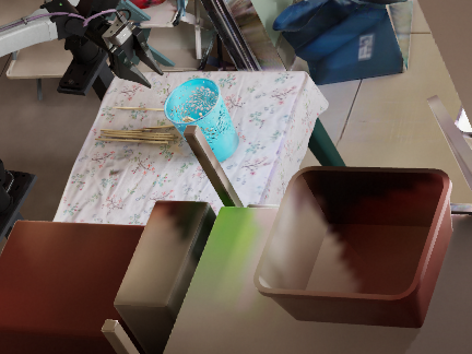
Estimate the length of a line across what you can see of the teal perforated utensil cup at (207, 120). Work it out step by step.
Physical size ≈ 19.0 cm
Edge pixels: (178, 85), (234, 151)
Apparent size = √((234 − 178)² + (151 − 85)²) = 87 px
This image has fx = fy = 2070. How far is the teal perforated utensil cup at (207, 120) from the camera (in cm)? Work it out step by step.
Distance = focal length × physical size / apparent size = 2070 × 19.0 / 87 = 452.1 cm
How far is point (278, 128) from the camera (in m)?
4.52
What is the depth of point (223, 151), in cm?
450.9
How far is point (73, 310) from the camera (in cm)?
315.0
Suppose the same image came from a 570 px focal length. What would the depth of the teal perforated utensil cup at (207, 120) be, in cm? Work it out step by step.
Distance = focal length × physical size / apparent size = 570 × 19.0 / 87 = 124.5 cm
